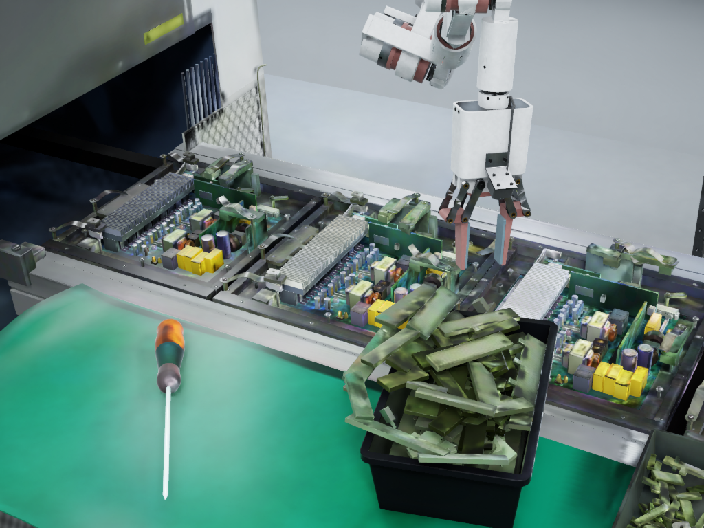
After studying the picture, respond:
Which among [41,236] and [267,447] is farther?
[41,236]

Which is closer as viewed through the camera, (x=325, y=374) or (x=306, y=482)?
(x=306, y=482)

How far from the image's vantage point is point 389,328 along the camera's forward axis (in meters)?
1.178

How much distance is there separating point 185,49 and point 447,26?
2.276 feet

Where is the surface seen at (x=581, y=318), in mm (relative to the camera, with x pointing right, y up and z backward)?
(291, -69, -1375)

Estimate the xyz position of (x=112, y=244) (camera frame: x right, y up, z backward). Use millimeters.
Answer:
(-345, 28, -1558)

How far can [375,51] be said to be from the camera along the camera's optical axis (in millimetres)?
1503

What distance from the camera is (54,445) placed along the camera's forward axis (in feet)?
3.925

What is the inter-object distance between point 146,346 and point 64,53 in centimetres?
43.6

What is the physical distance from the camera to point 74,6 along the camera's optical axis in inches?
58.17

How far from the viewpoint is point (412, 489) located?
3.475ft

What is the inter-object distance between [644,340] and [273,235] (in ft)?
1.713

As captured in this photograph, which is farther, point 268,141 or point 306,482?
point 268,141

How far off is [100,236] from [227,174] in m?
0.215

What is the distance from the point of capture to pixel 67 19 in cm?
147.1

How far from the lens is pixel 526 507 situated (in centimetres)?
108.6

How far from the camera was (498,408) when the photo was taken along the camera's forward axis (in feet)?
3.471

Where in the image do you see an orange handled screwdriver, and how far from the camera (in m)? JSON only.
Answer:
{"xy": [174, 345], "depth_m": 1.286}
